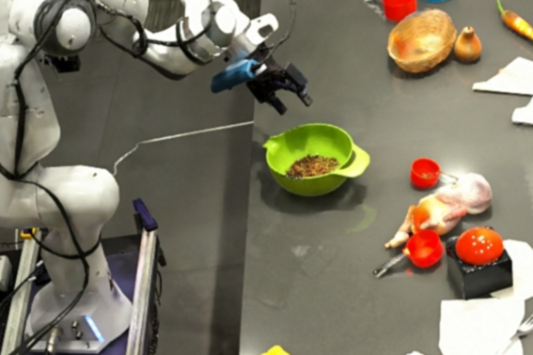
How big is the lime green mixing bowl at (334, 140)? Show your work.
Physical span ≈ 19.0 cm
Edges: (272, 175), (353, 142)
Span in pixels = sqrt((353 - 272)^2 + (175 - 142)^2) = 87 px
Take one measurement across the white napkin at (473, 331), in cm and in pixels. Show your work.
Physical span ≈ 14.1 cm
Edges: (440, 331), (515, 331)
Span in pixels = 515 - 440 = 75 px
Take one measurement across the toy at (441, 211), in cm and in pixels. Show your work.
Physical span ≈ 23.8 cm
Edges: (390, 240), (489, 185)
Span in pixels = sqrt((489 - 390)^2 + (240 - 185)^2) = 113 px
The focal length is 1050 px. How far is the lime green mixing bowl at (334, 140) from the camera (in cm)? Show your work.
Depth = focal length * physical span / span in pixels = 1050 * 19.0 / 87 = 229.3 cm
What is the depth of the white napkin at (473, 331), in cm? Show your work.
Depth = focal length * physical span / span in pixels = 1050 * 14.1 / 75 = 197.4 cm
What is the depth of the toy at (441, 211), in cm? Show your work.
Depth = focal length * physical span / span in pixels = 1050 * 23.8 / 113 = 221.2 cm
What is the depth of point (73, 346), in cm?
210.6
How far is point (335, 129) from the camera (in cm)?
230.9
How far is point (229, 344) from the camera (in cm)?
323.7
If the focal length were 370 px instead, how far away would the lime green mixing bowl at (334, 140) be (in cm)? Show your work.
Depth = focal length * physical span / span in pixels = 370 * 19.0 / 87 = 80.8 cm
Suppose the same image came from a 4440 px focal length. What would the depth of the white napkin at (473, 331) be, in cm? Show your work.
Depth = focal length * physical span / span in pixels = 4440 * 14.1 / 75 = 834.7 cm
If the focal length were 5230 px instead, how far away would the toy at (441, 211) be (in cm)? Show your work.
Depth = focal length * physical span / span in pixels = 5230 * 23.8 / 113 = 1101.5 cm
